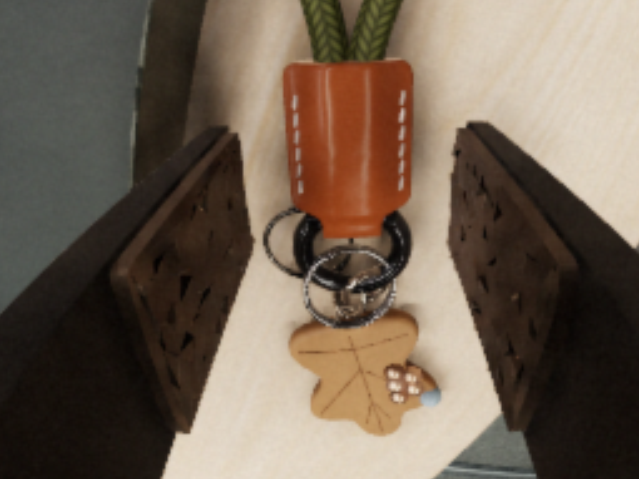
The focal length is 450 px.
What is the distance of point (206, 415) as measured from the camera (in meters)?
0.15

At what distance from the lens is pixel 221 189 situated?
67 millimetres

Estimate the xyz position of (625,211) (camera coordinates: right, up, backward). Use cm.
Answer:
(8.1, 0.6, -9.9)

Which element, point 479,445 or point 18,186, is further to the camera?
point 479,445

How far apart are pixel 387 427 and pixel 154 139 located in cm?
11.2

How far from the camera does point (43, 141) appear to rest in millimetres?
99

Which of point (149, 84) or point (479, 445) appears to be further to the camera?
point (479, 445)

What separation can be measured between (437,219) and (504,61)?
1.58 inches

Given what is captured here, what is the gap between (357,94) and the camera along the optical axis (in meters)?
0.08

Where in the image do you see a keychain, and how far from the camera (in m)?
(342, 189), 0.088 m

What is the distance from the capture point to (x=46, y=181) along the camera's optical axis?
10.5 centimetres

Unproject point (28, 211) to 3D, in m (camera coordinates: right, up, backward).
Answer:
(-0.084, 0.006, -0.111)

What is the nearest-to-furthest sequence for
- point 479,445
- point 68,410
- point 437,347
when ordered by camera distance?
point 68,410 < point 437,347 < point 479,445

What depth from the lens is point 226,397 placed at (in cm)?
14.3

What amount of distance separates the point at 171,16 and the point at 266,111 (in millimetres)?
33

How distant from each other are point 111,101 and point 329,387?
0.317 feet

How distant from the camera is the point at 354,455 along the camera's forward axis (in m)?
0.16

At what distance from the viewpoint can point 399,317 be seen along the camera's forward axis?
0.11m
